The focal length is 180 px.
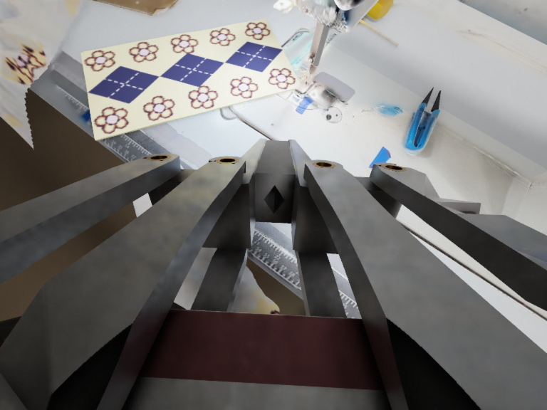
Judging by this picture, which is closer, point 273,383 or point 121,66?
point 273,383

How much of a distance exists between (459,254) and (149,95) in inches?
14.87

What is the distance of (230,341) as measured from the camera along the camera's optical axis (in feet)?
0.052

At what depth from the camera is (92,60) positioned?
21.8 cm

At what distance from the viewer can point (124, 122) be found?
198 mm

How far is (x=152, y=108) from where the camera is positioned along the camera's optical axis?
0.673 feet

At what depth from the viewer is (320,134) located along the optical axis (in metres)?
0.213

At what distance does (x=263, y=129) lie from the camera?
209 mm

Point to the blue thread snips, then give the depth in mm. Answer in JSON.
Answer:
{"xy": [422, 124], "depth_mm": 220}

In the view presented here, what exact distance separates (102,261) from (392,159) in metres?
0.253

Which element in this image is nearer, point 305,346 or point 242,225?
point 305,346

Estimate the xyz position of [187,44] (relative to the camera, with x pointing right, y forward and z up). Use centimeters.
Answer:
(-11.1, 23.4, 20.7)

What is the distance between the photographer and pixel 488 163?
217mm

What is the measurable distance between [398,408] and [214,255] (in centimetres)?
5.1

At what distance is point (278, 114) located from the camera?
217mm

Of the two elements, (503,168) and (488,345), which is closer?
(488,345)

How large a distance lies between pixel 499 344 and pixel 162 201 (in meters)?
0.037

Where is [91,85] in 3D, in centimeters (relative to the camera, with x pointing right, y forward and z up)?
(-20.9, 20.9, 13.7)
